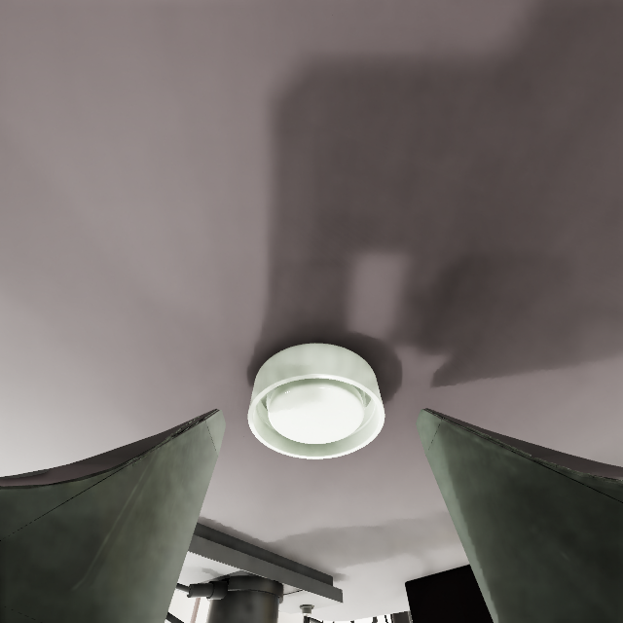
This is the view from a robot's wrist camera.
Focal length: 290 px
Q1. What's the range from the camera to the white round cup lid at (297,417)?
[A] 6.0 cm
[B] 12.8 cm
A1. B

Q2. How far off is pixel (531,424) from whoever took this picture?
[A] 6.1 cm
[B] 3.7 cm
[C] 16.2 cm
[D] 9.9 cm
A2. C

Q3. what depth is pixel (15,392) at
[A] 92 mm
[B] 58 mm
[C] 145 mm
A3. C

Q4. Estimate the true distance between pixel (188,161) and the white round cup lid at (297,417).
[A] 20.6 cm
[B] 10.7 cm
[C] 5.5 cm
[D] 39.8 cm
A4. B

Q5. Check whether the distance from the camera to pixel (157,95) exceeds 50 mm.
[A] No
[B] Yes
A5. B

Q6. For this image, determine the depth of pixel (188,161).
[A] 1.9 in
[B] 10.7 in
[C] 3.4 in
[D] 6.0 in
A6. C

